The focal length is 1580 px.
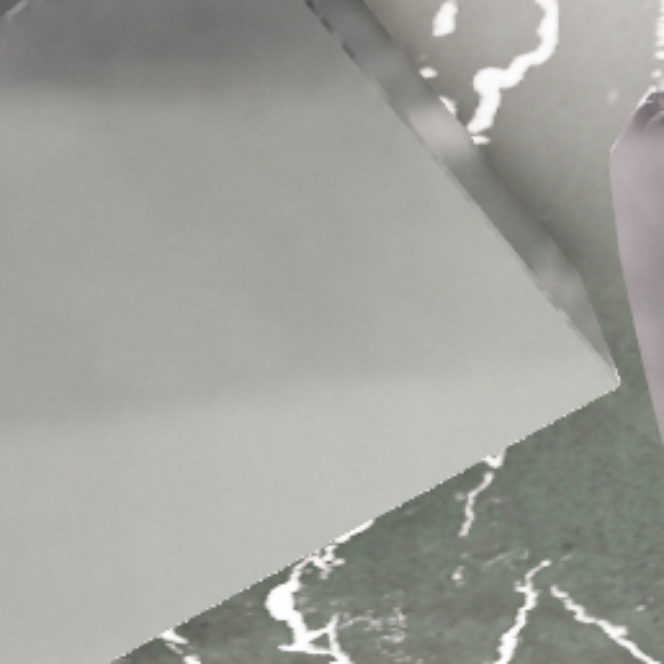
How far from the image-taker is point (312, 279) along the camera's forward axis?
8.13 inches

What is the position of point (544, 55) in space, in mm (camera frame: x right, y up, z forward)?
(29, 38, 222)

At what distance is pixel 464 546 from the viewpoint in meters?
0.282

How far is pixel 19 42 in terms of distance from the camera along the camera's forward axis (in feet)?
0.593

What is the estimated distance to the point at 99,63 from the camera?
0.602ft

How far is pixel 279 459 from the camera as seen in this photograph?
226 mm

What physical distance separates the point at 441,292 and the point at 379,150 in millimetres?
24

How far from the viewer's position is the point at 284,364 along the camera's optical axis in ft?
0.705

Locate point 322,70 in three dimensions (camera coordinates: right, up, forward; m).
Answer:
(-0.001, 0.031, 0.187)

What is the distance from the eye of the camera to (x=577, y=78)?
22.4cm

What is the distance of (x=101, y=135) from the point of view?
19.0 cm

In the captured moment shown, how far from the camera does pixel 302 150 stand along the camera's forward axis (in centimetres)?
19.4

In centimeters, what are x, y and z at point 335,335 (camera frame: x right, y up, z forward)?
(0.0, 0.0, 21.3)
